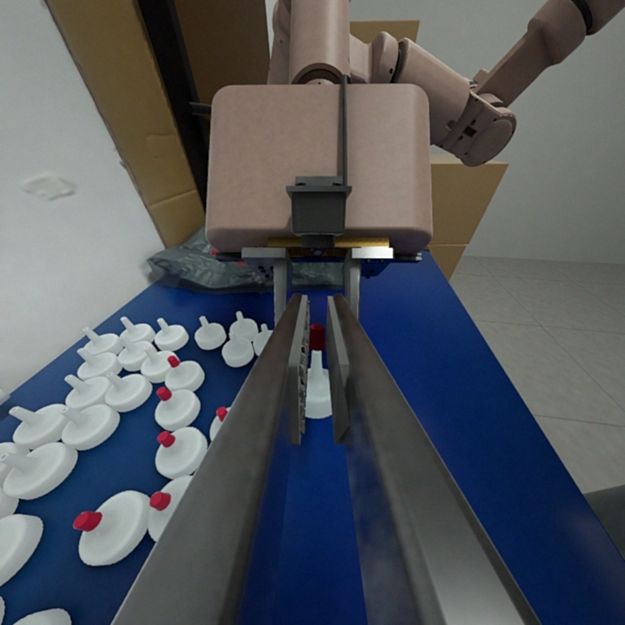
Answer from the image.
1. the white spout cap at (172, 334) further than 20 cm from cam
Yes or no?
Yes
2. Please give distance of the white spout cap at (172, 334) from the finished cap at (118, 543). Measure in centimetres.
~17.6 cm
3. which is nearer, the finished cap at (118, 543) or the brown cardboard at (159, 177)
The finished cap
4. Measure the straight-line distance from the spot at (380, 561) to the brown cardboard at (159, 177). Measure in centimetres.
~51.1 cm
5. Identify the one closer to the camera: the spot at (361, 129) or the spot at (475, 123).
The spot at (361, 129)
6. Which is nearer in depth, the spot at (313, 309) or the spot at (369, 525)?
The spot at (369, 525)
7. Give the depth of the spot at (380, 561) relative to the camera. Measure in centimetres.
~2.3 cm
